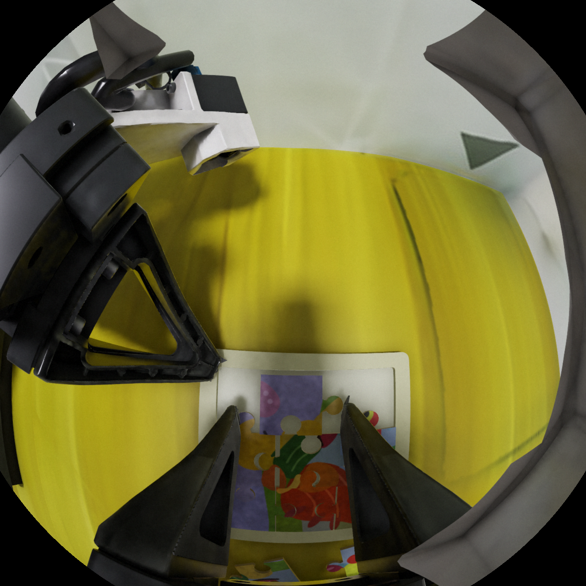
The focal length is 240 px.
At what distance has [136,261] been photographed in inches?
2.42

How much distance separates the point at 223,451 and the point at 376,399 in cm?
7.8

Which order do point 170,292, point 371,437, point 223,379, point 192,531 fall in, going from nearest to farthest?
point 192,531
point 371,437
point 170,292
point 223,379

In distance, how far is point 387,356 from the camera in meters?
0.112

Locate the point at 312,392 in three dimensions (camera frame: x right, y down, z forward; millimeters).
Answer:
(9, 47, 105)

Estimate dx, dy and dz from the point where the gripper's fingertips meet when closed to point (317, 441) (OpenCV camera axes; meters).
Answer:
(0.013, 0.019, 0.005)

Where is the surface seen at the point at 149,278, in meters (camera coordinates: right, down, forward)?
(-0.052, -0.005, 0.075)

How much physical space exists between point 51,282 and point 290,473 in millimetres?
121

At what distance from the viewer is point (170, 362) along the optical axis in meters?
0.086

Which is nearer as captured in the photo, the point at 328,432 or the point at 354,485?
the point at 354,485

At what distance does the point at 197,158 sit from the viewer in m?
0.086

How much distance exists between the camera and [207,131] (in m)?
0.079

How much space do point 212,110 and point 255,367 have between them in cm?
12.1

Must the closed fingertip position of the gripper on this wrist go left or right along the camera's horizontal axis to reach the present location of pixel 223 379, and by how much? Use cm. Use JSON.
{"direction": "left", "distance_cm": 3.4}

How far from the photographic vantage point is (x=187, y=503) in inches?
1.42

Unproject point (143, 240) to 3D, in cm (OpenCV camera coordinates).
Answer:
(-5.5, -1.9, 7.3)

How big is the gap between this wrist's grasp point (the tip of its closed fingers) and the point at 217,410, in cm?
3.8

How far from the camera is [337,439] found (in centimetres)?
9.7

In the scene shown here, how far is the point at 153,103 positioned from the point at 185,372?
119 millimetres

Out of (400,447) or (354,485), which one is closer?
(354,485)

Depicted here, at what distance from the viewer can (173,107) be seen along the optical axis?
0.238ft

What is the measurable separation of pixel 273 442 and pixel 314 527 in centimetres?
5.6

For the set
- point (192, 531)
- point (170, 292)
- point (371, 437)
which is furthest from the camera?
point (170, 292)

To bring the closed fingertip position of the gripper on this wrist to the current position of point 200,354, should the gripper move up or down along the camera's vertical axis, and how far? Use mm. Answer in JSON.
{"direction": "up", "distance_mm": 26}

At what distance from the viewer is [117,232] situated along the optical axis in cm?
5.4

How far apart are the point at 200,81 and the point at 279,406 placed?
15.5cm
